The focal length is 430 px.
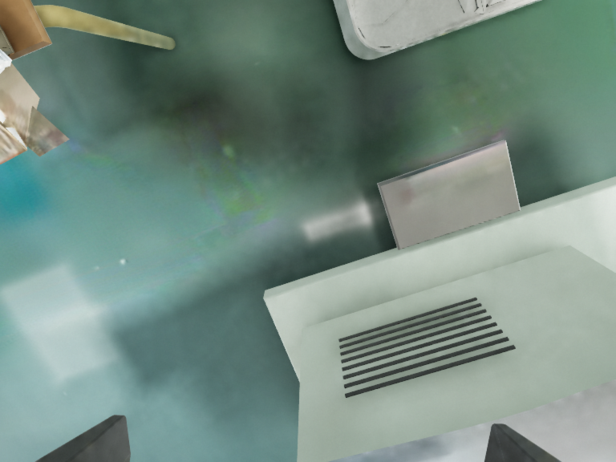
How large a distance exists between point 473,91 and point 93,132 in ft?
2.72

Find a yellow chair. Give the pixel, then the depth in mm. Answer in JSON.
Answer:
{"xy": [22, 38], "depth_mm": 474}

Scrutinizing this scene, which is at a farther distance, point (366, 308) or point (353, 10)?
point (366, 308)

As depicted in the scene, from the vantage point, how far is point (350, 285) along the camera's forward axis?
100.8 cm

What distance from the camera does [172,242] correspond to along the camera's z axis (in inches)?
40.77

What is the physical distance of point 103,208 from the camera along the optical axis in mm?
1010

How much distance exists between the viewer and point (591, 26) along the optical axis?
2.876ft

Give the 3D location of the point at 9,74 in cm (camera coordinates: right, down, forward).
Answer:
(-29.2, -15.3, 42.4)

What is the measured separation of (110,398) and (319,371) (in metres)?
0.68

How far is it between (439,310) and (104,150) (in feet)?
2.65

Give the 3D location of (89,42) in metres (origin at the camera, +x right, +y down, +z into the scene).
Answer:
(-0.452, -0.390, 0.895)

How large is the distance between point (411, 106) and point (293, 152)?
271 mm

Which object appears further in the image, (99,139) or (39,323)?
(39,323)

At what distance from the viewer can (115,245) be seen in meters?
1.04

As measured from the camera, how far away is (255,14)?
2.872ft

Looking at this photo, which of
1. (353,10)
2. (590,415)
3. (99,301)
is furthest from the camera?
(99,301)

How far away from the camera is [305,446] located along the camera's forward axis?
27.16 inches

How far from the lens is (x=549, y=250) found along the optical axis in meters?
0.98
